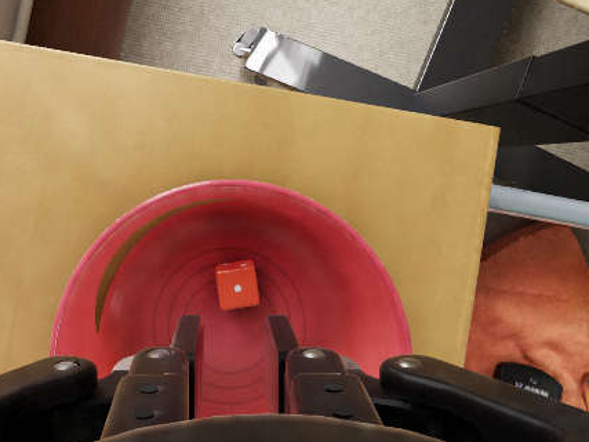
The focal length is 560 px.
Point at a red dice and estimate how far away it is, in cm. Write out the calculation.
Pixel: (233, 292)
Endpoints: (233, 262), (240, 307)
Apparent size = √((240 − 233)² + (307 − 262)²) = 46 px
True size ≈ 1.7 cm
Distance from the camera = focal length × true size / apparent size = 560 × 1.7 / 46 = 20.7 cm
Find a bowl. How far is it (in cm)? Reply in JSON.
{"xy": [120, 254], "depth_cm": 21.6}
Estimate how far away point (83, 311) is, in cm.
20.4
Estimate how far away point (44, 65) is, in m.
0.238
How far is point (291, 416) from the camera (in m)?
0.033
